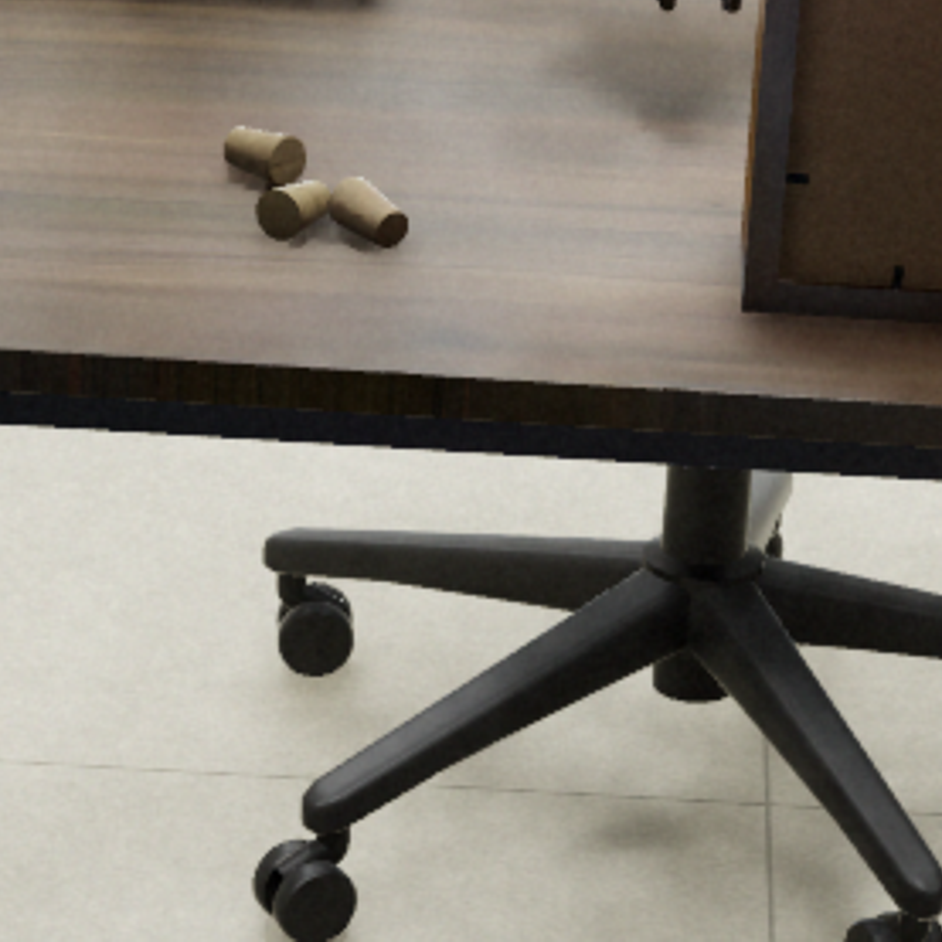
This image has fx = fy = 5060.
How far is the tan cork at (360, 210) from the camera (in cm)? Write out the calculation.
Physical span ≈ 3.5 cm
Opposite edges: (333, 187), (397, 241)
Span in pixels = sqrt((397 - 333)^2 + (241 - 187)^2) = 84 px
Depth = focal length * physical span / span in pixels = 5060 * 3.5 / 84 = 210.8 cm
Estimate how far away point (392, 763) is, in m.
2.981
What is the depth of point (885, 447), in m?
1.973
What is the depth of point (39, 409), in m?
1.957
